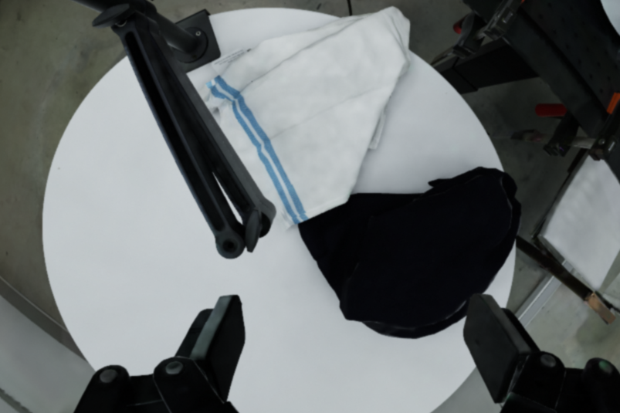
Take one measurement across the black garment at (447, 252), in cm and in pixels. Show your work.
Physical size ≈ 29.4 cm
Edges: (325, 279), (515, 238)
Apparent size = sqrt((515 - 325)^2 + (279 - 238)^2) = 194 px
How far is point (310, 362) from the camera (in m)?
0.630
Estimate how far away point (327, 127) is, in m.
0.458
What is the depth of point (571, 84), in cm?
34.6
